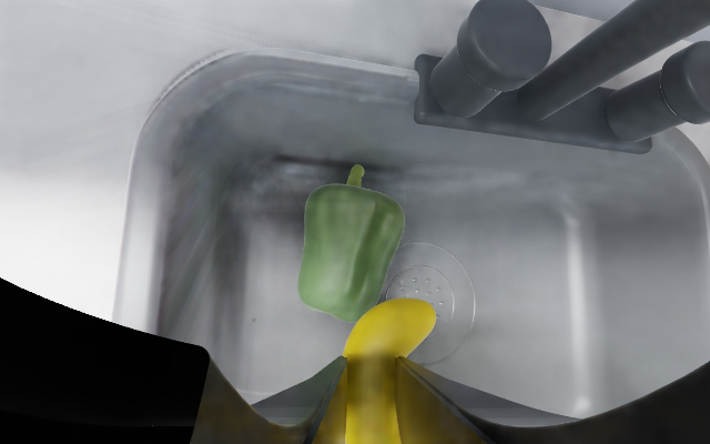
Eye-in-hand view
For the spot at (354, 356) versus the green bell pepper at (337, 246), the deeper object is the green bell pepper at (337, 246).
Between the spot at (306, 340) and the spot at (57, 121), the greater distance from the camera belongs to the spot at (306, 340).
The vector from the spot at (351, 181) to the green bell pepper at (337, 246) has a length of 3.7 cm.
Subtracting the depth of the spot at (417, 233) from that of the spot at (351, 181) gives -3.0 cm.
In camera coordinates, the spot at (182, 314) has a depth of 11.6 cm.
